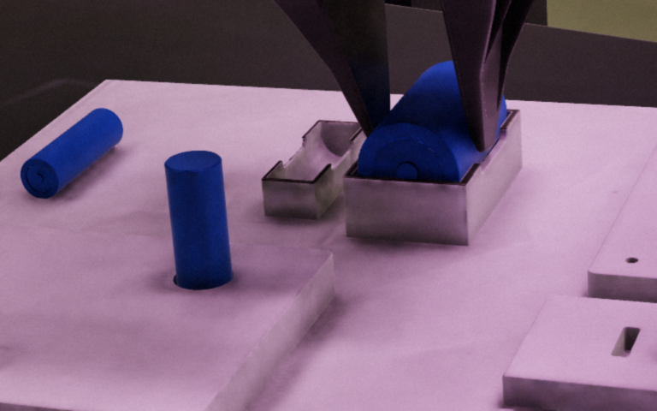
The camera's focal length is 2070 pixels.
Which of these is closer to the viewer: the thin blue rod @ (x=72, y=152) or the blue peg @ (x=196, y=196)?
A: the thin blue rod
B: the blue peg
Answer: B
Which of these is closer to the viewer: the point at (x=70, y=91) or the point at (x=383, y=370)?
A: the point at (x=383, y=370)
B: the point at (x=70, y=91)
Answer: A
Which of these is closer to the viewer: the point at (x=105, y=24) or the point at (x=393, y=284)?
A: the point at (x=393, y=284)
B: the point at (x=105, y=24)
Answer: A
Which of these is closer to the viewer: the point at (x=36, y=209) or the point at (x=298, y=350)?
A: the point at (x=298, y=350)
B: the point at (x=36, y=209)
Answer: A
What's the distance between the thin blue rod @ (x=72, y=152) and the blue peg @ (x=196, y=196)?
A: 13cm
B: 21cm
Answer: A
Give me the depth of the point at (x=529, y=163).
A: 35cm
B: 18cm
C: 9cm
D: 69cm
Answer: D
